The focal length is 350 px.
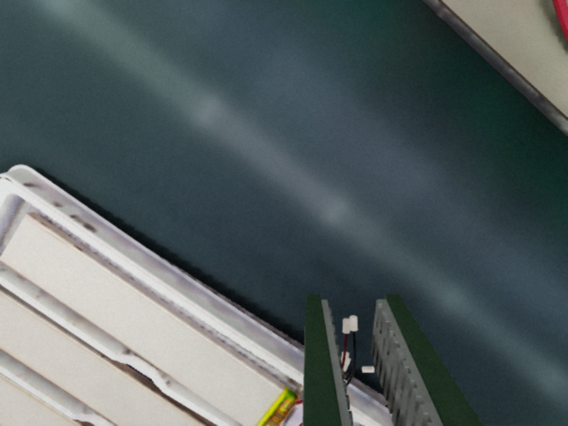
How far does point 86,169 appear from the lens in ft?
0.456

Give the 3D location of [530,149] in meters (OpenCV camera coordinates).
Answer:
(0.096, -0.025, 0.136)

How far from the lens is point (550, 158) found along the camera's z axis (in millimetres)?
137

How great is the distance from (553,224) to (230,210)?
0.436ft

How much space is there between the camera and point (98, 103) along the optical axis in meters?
0.133

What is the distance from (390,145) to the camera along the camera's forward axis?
13.6 centimetres

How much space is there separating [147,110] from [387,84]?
0.092m

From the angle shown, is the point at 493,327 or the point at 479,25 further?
the point at 493,327

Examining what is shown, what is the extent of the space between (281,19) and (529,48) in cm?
9.0

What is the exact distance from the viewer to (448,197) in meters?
0.140

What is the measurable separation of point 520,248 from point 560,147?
0.042 m

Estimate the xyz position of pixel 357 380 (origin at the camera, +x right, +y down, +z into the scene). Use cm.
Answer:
(3.3, 7.7, 15.9)

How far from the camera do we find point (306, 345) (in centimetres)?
9.1

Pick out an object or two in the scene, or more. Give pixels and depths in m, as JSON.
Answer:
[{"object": "white plastic cell tray", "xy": [250, 335], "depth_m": 0.133}]

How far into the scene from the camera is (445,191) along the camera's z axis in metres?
0.140

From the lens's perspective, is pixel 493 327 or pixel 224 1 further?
pixel 493 327

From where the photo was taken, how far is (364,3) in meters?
0.125
